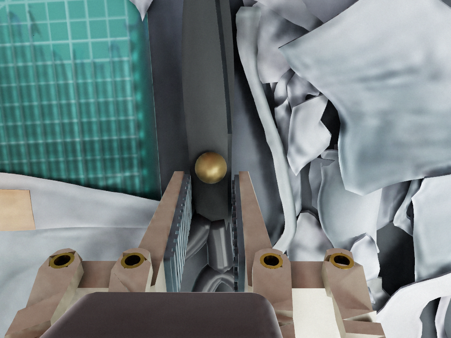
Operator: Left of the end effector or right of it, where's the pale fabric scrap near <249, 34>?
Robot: Right, I think.
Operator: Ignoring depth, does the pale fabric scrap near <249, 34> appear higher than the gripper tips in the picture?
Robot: Yes.
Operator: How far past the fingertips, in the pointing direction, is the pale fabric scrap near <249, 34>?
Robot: Approx. 1.8 in.
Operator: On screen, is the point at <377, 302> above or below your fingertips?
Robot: In the image, the point at <377, 302> is below the fingertips.
